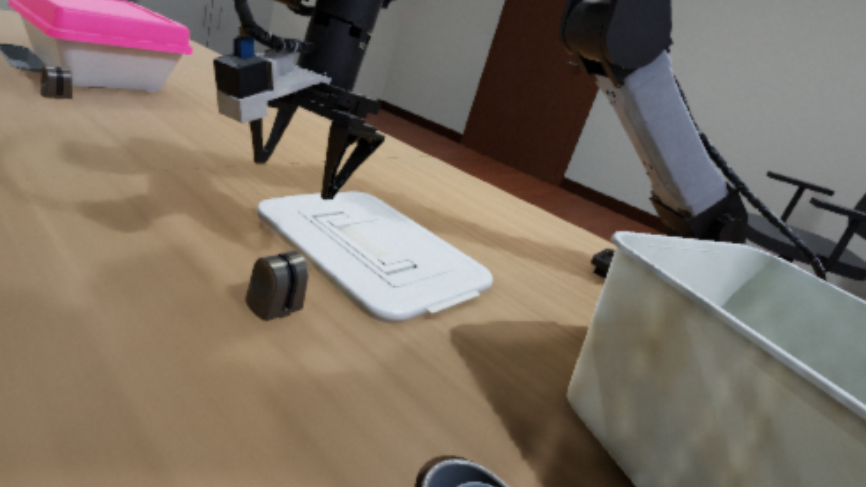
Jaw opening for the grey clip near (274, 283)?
I'd put it at 4.9 cm.
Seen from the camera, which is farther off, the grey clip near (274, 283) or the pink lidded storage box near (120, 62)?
Looks like the pink lidded storage box.
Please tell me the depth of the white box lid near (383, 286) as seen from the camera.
The depth is 47.5 cm.
